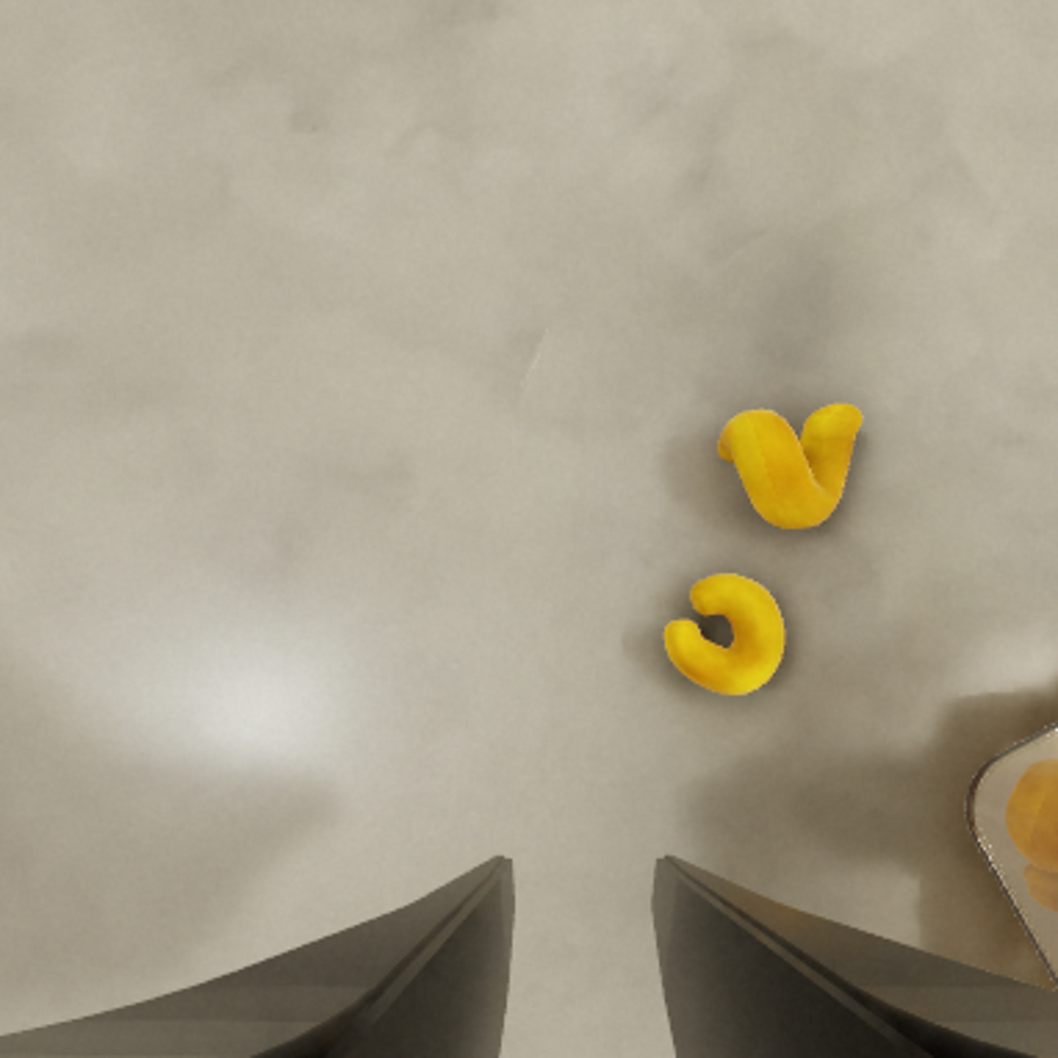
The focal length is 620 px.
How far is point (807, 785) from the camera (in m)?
0.178
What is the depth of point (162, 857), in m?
0.173
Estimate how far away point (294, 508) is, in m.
0.185
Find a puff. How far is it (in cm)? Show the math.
Position in the image: (821, 461)
Opposite edges: (789, 424), (789, 529)
Apparent span = 529 - 424 = 105 px
True span ≈ 2.8 cm
Depth = focal length × true span / apparent span = 620 × 2.8 / 105 = 16.5 cm
